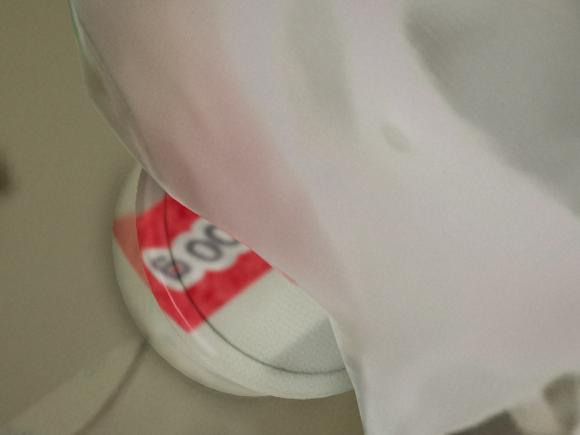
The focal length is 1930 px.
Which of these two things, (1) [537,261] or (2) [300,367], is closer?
(1) [537,261]

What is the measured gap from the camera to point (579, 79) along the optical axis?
0.517 m

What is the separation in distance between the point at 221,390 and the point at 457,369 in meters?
0.101

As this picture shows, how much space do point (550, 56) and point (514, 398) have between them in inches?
4.41

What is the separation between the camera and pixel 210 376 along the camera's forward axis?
61.7 centimetres

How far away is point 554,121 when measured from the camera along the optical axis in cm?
51.2

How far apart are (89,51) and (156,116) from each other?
0.103 feet

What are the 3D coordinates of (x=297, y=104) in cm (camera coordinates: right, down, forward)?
(0.2, -3.0, 50.8)

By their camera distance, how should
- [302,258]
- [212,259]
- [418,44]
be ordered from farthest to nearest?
[212,259]
[302,258]
[418,44]

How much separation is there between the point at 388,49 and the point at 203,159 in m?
0.071

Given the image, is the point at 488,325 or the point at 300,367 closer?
the point at 488,325

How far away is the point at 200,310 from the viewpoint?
0.594 m

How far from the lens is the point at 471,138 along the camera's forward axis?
501 mm

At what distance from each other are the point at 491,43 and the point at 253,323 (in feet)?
0.457

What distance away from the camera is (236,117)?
52.6 cm

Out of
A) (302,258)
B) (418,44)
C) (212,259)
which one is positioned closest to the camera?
(418,44)

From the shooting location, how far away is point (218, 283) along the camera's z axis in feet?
1.967

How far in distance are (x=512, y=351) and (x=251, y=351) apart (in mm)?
88

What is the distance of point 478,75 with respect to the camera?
0.503 meters

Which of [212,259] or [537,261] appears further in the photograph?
[212,259]

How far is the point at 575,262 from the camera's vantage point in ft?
1.725

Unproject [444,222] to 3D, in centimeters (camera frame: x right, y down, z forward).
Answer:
(4.1, 0.1, 51.0)

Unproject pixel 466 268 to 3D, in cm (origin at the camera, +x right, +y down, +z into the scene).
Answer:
(4.8, 1.4, 52.3)
